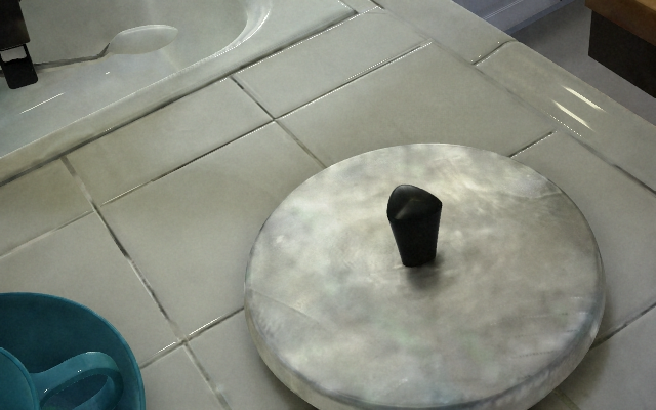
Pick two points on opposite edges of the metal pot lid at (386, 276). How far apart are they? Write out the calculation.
True size ≈ 15.3 cm
Endpoints: (245, 276), (605, 276)
Apparent size = 605 - 245 = 360 px
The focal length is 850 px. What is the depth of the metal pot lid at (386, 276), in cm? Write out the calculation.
Depth = focal length * true size / apparent size = 850 * 15.3 / 360 = 36.1 cm
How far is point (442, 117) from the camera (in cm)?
47.2
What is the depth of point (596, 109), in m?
0.46
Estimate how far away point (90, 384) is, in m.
0.36
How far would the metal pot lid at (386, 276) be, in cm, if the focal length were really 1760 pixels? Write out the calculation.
Depth = focal length * true size / apparent size = 1760 * 15.3 / 360 = 74.8 cm
